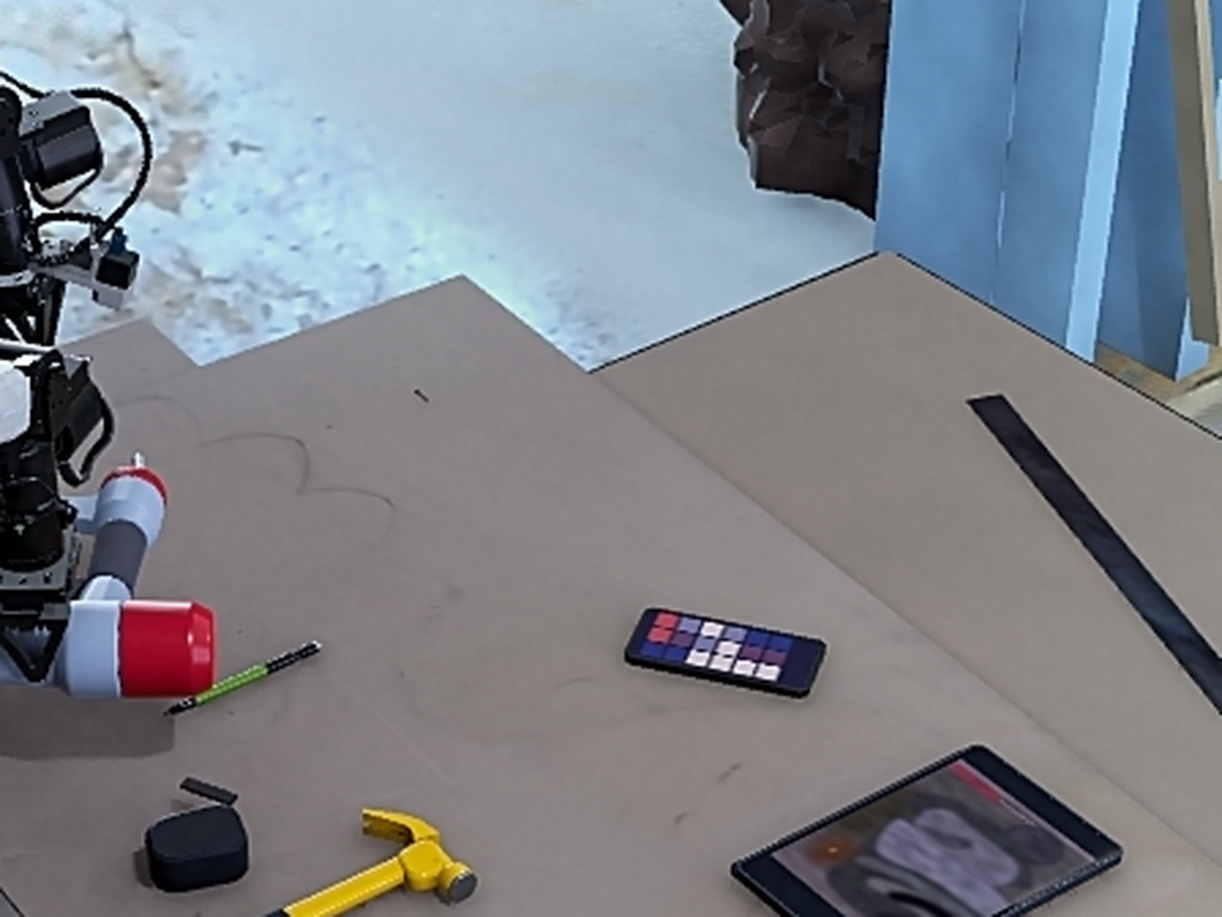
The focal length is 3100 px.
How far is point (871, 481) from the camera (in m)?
2.83
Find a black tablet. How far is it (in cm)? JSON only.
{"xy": [975, 809], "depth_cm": 243.0}
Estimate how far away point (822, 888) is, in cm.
236.2
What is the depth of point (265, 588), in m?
2.71
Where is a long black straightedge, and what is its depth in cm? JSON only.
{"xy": [1146, 588], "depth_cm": 268.1}
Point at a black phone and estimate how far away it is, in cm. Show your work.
Location: (713, 653)
Endpoints: (633, 634), (818, 671)
Size in pixels = √((818 - 633)² + (671 - 634)²) = 189 px
Physical size ≈ 16.0 cm
Distance = focal length × physical size / size in pixels = 3100 × 16.0 / 189 = 262.4 cm
